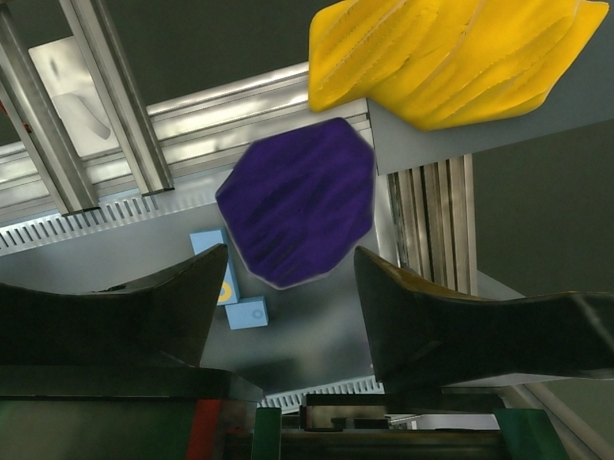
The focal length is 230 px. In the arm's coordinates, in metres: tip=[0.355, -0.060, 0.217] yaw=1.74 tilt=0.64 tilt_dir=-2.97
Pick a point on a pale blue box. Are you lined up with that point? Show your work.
Pale blue box: at (247, 313)
Spot straight below the gripper: (293, 204)
Offset right in the image: about -0.063 m
Offset up in the image: about -0.162 m
Image right, in the arm's axes = (cos(yaw), sin(yaw)) = (cos(1.74), sin(1.74)) = (-0.168, 0.986)
Image up, in the arm's axes = (-sin(yaw), cos(yaw)) = (-0.986, -0.168)
Move = offset right * image right + offset up * image up = -0.063 * (-0.168, 0.986) + (-0.162) * (-0.986, -0.168) = (0.170, -0.035) m
Target = tip + move = (0.355, -0.060) + (0.170, -0.035) = (0.525, -0.095) m
Distance to move = sqrt(0.170^2 + (-0.035)^2) = 0.174 m
Lined up (within 0.02 m)? 0.174 >= 0.02, so no
